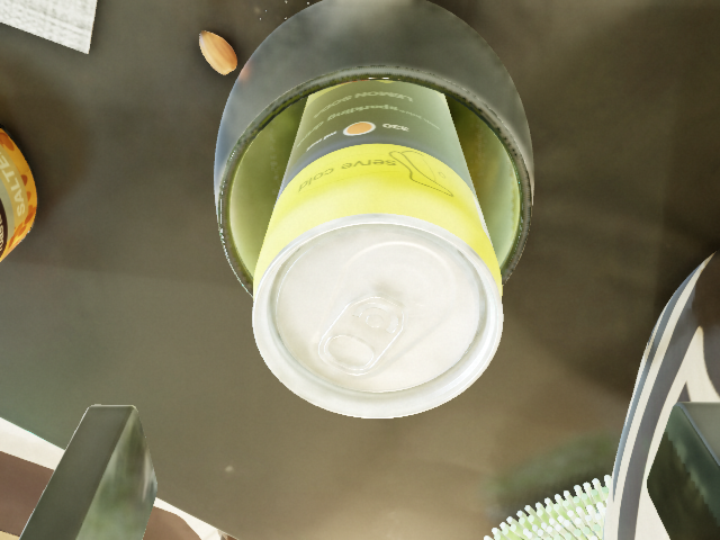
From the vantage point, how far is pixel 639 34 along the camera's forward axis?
25.1 cm

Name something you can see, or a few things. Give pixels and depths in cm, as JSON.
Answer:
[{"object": "spilt almond", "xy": [210, 50], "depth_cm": 24.9}, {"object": "can", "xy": [406, 335], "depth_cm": 13.9}]

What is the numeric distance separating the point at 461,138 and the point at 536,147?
4.2cm

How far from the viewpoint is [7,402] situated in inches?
14.07

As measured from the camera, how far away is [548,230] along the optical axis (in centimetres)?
29.8

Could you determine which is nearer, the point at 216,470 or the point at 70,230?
the point at 70,230

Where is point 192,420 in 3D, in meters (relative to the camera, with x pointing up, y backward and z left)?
(-0.088, -0.365, 0.098)

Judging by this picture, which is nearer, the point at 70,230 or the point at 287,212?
the point at 287,212

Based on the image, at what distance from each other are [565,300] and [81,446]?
27.3cm

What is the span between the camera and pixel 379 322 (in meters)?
0.135

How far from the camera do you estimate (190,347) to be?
336mm

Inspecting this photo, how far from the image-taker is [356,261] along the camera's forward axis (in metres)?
0.129

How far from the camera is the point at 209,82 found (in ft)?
0.858

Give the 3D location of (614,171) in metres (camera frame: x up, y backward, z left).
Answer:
(0.045, -0.282, -0.116)

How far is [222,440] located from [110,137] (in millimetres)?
191

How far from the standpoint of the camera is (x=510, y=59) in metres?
0.256

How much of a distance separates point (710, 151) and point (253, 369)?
25.0cm

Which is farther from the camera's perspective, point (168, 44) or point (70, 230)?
point (70, 230)
